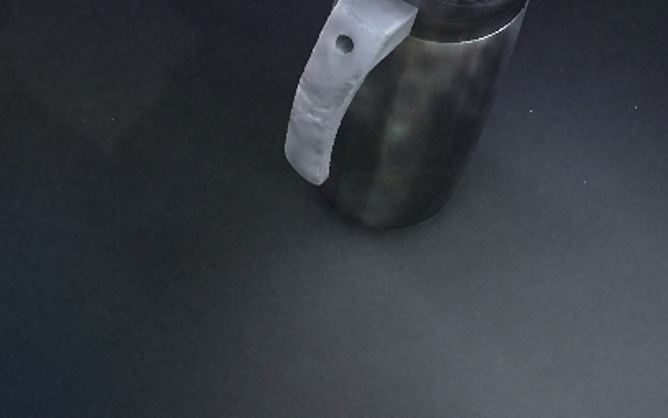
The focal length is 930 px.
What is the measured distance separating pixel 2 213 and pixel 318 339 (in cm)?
19.4

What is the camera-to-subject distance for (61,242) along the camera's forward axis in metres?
0.536

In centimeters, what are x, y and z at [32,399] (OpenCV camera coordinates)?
(-15.9, 10.0, 50.2)

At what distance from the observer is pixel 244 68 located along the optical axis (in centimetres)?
58.9

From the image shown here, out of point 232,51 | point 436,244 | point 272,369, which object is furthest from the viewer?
point 232,51

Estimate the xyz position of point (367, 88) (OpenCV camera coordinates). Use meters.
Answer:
(0.015, -0.055, 0.421)

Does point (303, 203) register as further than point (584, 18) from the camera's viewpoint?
No

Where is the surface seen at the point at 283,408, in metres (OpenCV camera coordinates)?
(-0.027, 0.109, 0.510)

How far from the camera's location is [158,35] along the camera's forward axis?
592 millimetres

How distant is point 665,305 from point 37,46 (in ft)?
1.362

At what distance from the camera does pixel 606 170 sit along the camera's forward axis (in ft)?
1.911

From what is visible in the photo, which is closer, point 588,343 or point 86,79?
point 588,343

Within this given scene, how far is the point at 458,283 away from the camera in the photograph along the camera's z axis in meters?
0.545

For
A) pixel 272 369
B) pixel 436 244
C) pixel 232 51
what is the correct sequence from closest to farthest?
pixel 272 369, pixel 436 244, pixel 232 51

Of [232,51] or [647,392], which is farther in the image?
[232,51]

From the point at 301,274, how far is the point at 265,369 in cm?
5.9

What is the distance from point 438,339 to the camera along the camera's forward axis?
0.532 metres

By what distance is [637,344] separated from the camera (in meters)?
0.540

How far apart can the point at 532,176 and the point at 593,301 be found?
86 mm

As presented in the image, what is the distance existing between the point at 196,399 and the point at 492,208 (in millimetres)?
208

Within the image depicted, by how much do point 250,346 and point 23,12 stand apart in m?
0.257

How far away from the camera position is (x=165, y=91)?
0.578 m

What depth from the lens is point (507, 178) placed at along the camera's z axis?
1.885 feet
